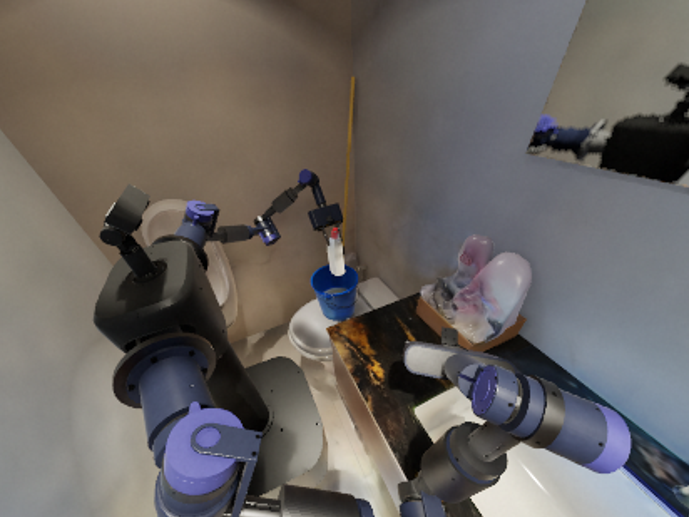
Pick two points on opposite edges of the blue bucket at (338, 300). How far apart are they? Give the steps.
Actual size ≈ 21.4 cm
Edges: (316, 292), (355, 292)
Apparent size = 355 − 316 = 39 px
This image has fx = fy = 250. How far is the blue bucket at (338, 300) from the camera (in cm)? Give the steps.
Distance = focal length × actual size / apparent size = 250 × 21.4 / 39 = 137.2 cm
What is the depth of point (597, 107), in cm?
50.0
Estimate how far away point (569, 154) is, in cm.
56.4
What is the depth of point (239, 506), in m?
0.343
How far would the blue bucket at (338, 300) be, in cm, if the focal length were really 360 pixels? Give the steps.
Distance = focal length × actual size / apparent size = 360 × 21.4 / 39 = 197.5 cm
